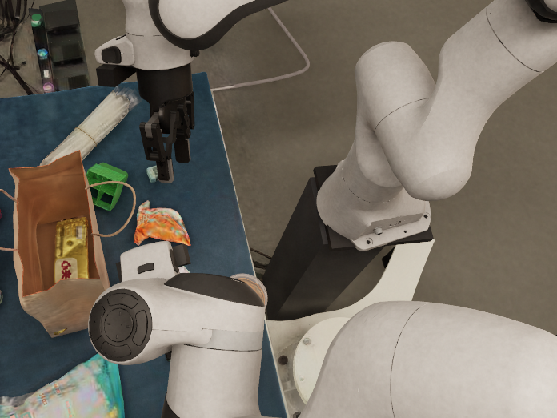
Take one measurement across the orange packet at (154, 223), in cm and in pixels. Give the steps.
Physical size ~ 8.4 cm
Edges: (137, 223), (183, 223)
Size in pixels = 183 - 137 = 46 px
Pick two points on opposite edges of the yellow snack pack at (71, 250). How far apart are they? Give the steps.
Physical size ~ 5.6 cm
Edges: (54, 250), (87, 250)
Size in pixels = 87 - 54 = 33 px
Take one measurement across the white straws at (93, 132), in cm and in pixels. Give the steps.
Physical size ~ 5.0 cm
Edges: (82, 122), (101, 140)
Size in pixels = sqrt((101 - 82)**2 + (140 - 122)**2) = 26 px
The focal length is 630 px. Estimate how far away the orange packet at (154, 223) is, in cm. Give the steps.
Distance = focal length * physical size / size in pixels = 630 * 8.4 / 46 = 115.0 cm
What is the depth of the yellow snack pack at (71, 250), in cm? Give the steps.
Distance = focal length * physical size / size in pixels = 630 * 5.6 / 33 = 106.9 cm
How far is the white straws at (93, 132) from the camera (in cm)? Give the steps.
Distance = focal length * physical size / size in pixels = 630 * 5.0 / 26 = 121.2 cm
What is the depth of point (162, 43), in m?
0.806
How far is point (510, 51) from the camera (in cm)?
76.7
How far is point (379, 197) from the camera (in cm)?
105.7
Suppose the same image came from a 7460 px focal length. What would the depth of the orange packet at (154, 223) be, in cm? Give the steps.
Distance = focal length * physical size / size in pixels = 7460 * 8.4 / 46 = 1362.3 cm
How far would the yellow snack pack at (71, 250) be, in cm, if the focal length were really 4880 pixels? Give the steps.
Distance = focal length * physical size / size in pixels = 4880 * 5.6 / 33 = 828.1 cm
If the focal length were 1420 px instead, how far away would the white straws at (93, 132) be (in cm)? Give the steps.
Distance = focal length * physical size / size in pixels = 1420 * 5.0 / 26 = 273.1 cm
